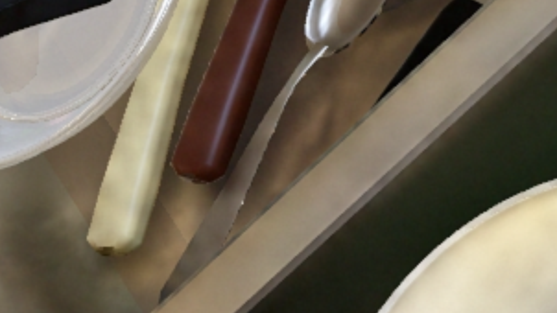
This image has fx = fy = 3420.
Q1. how much further back is the spot at pixel (43, 205) compared to the spot at pixel (373, 288)
A1. Approximately 218 millimetres.

Q2. how much further back is the cream handled knife at (142, 111) compared to the spot at pixel (458, 87)
A2. Approximately 214 millimetres.

Q3. how much further back is the red handled knife at (225, 98) compared to the spot at pixel (286, 192)
A3. Approximately 182 millimetres.

Q4. how much further back is the spot at pixel (124, 146) compared to the spot at pixel (404, 168)
A4. Approximately 212 millimetres.

Q5. Tell me if the spot at pixel (185, 297) is nearer to the camera than 600 millimetres. Answer yes or no.
A5. no

Q6. How long would a straight line from the red handled knife at (225, 98) to the cream handled knife at (142, 111) be?
A6. It's about 30 millimetres.

